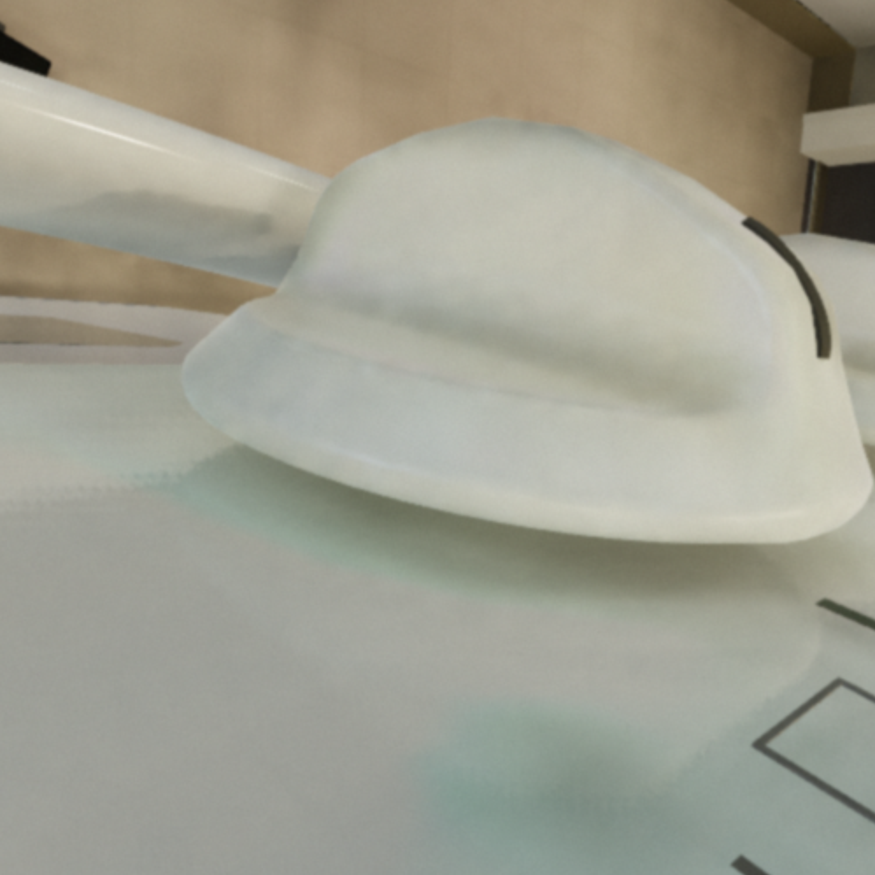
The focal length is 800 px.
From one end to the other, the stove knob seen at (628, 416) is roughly 5.2 cm.
